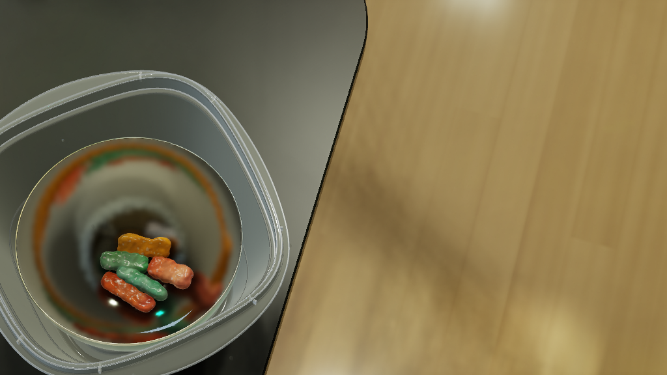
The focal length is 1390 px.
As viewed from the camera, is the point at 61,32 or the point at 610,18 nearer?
the point at 61,32

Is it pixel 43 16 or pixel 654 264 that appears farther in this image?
pixel 654 264

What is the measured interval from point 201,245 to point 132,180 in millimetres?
54

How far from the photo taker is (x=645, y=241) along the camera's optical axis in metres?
1.64

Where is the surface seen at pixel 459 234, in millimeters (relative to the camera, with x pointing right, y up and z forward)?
(147, -54, 1630)

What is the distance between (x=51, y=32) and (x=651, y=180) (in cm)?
97.7

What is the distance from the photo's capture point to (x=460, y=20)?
1757 millimetres

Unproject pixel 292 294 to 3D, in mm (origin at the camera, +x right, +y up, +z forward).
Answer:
(-47, -122, 1588)

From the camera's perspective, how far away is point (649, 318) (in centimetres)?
159.6

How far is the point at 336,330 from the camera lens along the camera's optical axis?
1572 mm

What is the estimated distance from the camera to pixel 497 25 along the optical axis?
69.13 inches

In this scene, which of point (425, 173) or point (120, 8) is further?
point (425, 173)

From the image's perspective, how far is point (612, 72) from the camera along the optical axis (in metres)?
1.73

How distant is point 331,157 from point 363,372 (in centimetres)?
73.1

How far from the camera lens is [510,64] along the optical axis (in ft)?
5.68

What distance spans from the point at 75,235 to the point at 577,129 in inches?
39.74

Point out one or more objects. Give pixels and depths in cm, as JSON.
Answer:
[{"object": "yellow-orange gummy sweet", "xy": [157, 243], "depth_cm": 80.2}, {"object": "green gummy sweet", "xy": [140, 260], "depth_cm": 80.1}]

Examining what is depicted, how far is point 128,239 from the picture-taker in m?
0.80
